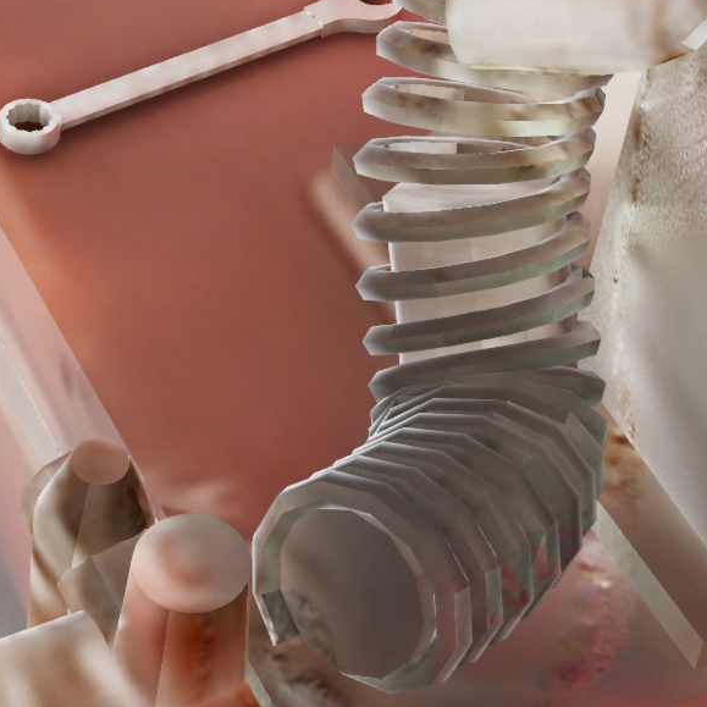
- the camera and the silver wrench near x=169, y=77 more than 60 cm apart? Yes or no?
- Yes
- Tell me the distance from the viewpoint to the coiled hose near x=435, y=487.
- 55.8 cm
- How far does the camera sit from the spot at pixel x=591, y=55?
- 51.8 cm
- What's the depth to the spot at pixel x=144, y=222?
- 72.2 cm
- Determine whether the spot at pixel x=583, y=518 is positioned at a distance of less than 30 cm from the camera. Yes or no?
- No
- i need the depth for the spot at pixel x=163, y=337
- 68.6 cm
